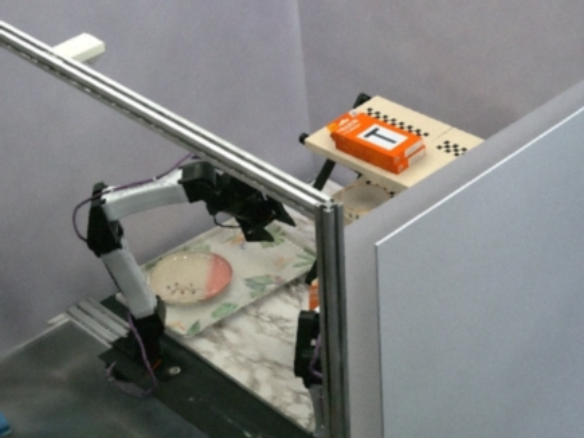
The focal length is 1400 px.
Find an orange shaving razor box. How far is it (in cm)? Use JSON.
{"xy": [394, 144], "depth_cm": 303.2}
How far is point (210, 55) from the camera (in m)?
3.40
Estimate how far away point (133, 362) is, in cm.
323.2
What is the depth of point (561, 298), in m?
2.49
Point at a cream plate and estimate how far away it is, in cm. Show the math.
Location: (204, 278)
Edge pixels: (147, 277), (232, 277)
Size in the image = 232 − 147 = 85 px
Actual size ≈ 21.0 cm
Distance from the camera = focal length × actual size / size in the image = 1400 × 21.0 / 85 = 345.9 cm
